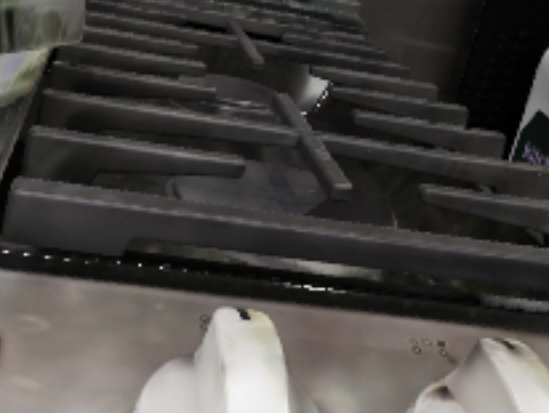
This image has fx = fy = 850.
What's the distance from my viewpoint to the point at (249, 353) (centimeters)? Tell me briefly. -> Depth: 20.4 centimeters.
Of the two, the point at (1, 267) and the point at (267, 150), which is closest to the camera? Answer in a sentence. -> The closer one is the point at (1, 267).
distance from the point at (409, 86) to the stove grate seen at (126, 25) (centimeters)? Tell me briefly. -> Approximately 19.9 centimeters.
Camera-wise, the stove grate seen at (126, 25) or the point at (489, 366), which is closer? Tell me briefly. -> the point at (489, 366)
